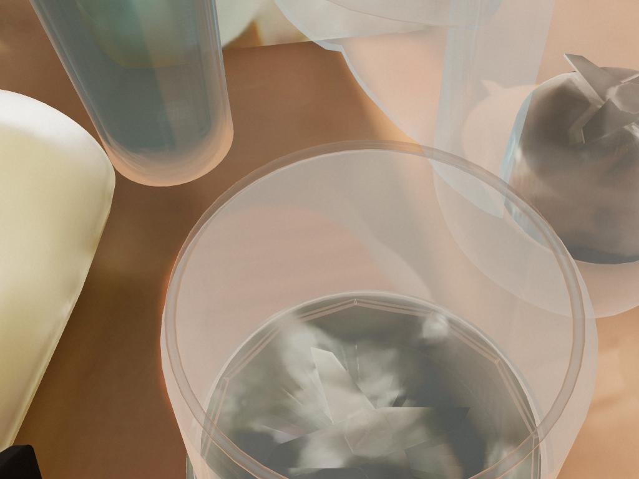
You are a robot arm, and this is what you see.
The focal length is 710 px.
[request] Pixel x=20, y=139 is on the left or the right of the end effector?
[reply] Left.
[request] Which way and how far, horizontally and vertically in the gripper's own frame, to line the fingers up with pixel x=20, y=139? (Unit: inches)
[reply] Left: 3.6 inches, up: 0.6 inches.
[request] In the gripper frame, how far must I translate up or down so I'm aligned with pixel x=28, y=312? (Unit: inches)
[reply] Down: 0.9 inches.
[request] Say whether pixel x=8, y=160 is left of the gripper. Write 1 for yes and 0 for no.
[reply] 1
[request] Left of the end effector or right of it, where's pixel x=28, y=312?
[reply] Left.
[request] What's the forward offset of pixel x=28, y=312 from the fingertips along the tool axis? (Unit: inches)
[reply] ~3.1 inches.
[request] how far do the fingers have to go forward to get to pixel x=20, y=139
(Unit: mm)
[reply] ~112 millimetres.
